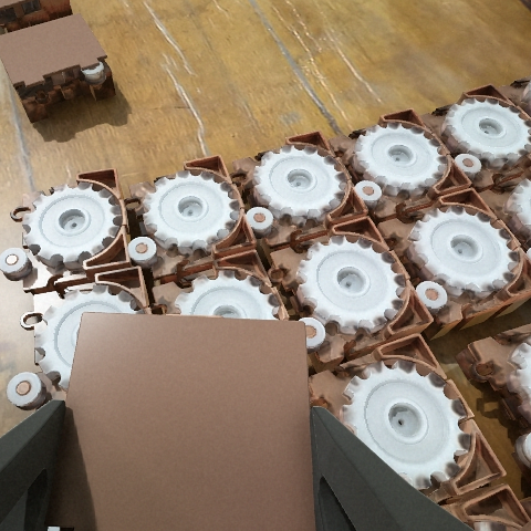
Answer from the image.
Compute the distance between the fingertips and the notched wheel at x=75, y=224. In cm, please.

14.2 centimeters

